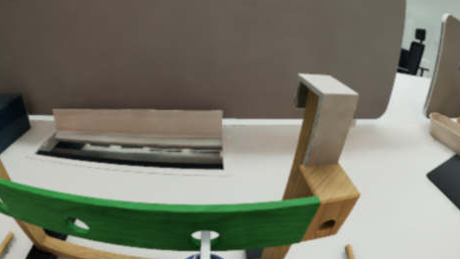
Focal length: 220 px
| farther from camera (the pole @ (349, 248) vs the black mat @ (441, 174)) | The black mat |
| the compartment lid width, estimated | 7.0 centimetres |
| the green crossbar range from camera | 8.0 centimetres |
